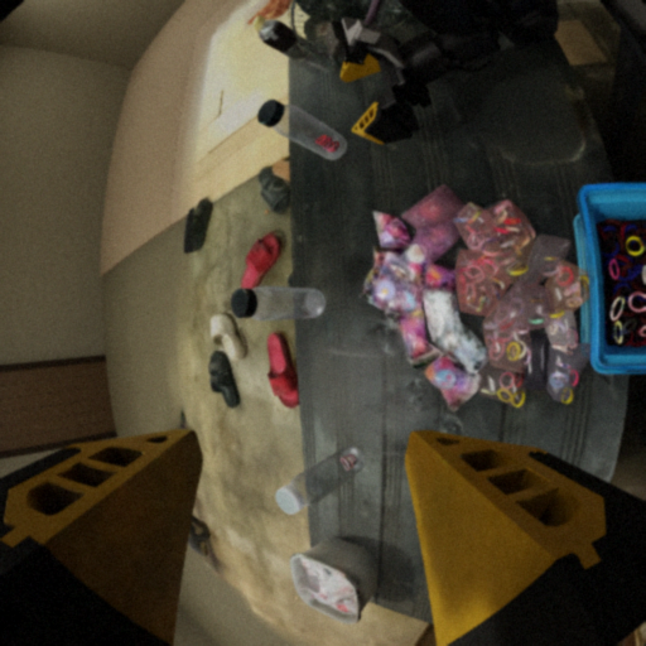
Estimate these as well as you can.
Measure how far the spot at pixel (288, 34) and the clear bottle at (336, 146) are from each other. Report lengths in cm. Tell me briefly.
approx 28.9cm
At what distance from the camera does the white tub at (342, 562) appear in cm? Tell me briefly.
The camera is 40.0cm from the white tub at (342, 562).
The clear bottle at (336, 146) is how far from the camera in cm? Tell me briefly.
Estimated at 41.3cm.
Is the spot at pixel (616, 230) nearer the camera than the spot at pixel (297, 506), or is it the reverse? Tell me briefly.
The spot at pixel (616, 230) is nearer the lens.
